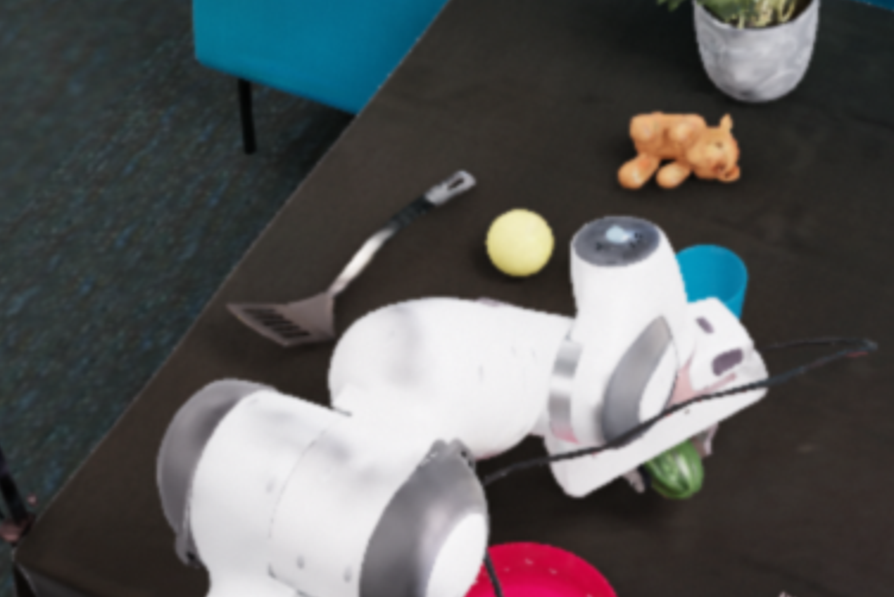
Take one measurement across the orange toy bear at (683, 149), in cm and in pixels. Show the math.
True size: about 10.2 cm
Opposite edges: (637, 149), (737, 149)
Size in the image = 737 - 637 = 100 px
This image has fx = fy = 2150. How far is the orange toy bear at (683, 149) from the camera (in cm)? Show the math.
Distance = focal length * true size / size in the image = 2150 * 10.2 / 100 = 219.3 cm
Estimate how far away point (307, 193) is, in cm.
224.2
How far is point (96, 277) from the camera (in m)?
2.941
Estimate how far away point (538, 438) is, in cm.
200.8
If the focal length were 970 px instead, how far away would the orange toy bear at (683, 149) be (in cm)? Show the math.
Distance = focal length * true size / size in the image = 970 * 10.2 / 100 = 98.9 cm
